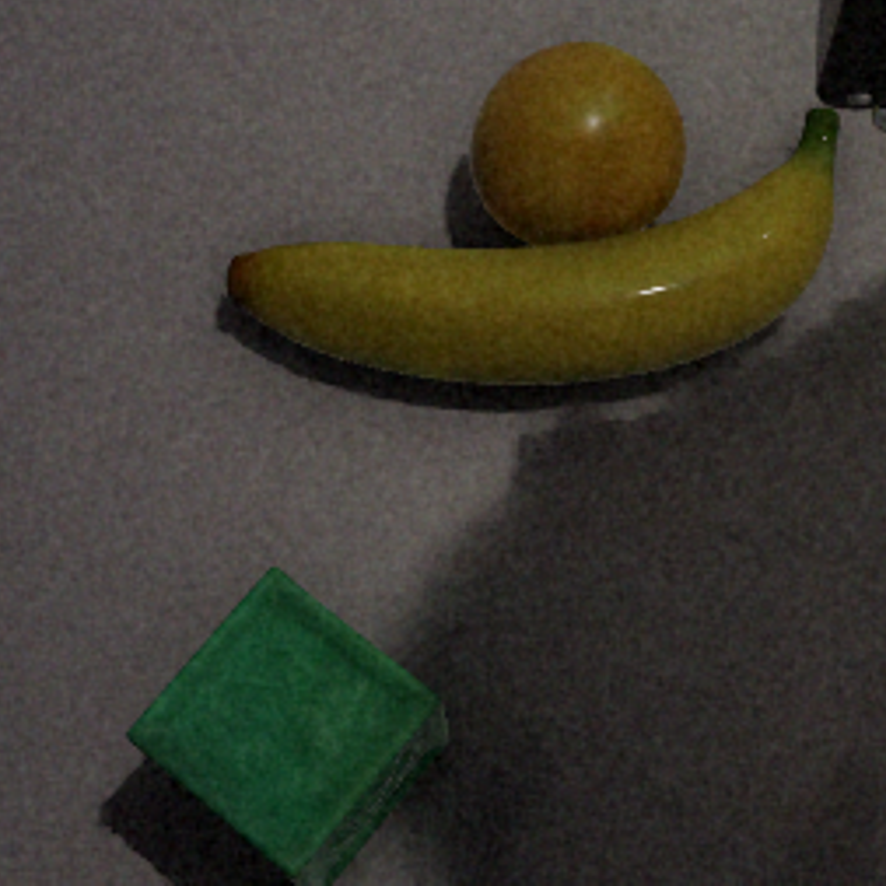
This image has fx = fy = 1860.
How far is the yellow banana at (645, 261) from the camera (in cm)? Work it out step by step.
Physical span ≈ 15.1 cm
Opposite edges: (311, 346), (832, 214)
Span in the image = √((832 − 311)² + (346 − 214)²) = 537 px
Depth = focal length × physical span / span in the image = 1860 × 15.1 / 537 = 52.3 cm
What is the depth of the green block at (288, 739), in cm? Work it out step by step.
Physical span ≈ 5.3 cm
Opposite edges: (220, 819), (370, 643)
Span in the image = √((370 − 220)² + (819 − 643)²) = 231 px
Depth = focal length × physical span / span in the image = 1860 × 5.3 / 231 = 42.7 cm
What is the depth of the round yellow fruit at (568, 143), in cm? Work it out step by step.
Physical span ≈ 6.1 cm
Opposite edges: (469, 143), (685, 143)
Span in the image = 685 − 469 = 216 px
Depth = focal length × physical span / span in the image = 1860 × 6.1 / 216 = 52.5 cm
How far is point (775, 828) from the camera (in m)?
0.49
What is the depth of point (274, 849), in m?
0.43
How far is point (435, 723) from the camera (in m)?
0.46
